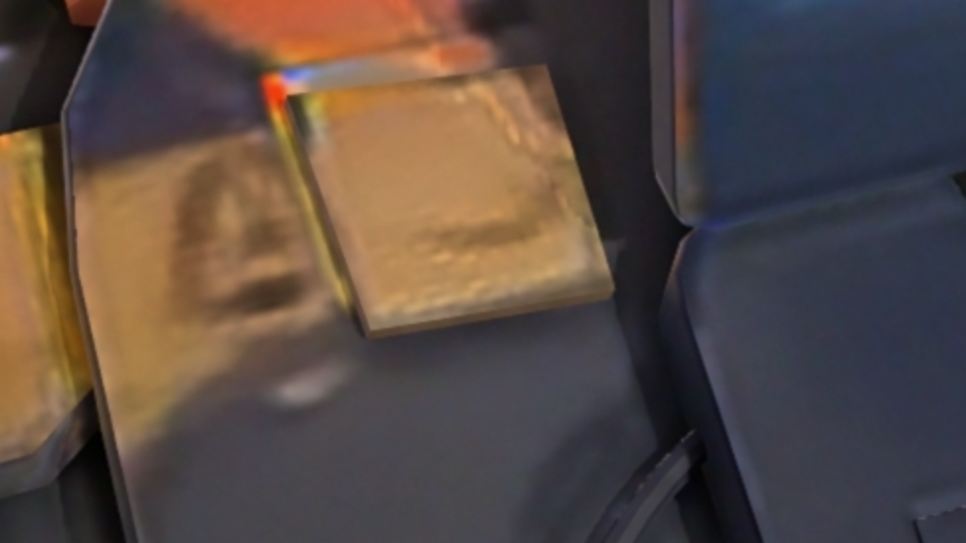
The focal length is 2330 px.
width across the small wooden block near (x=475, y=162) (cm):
2.5
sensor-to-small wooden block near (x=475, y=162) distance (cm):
22.5
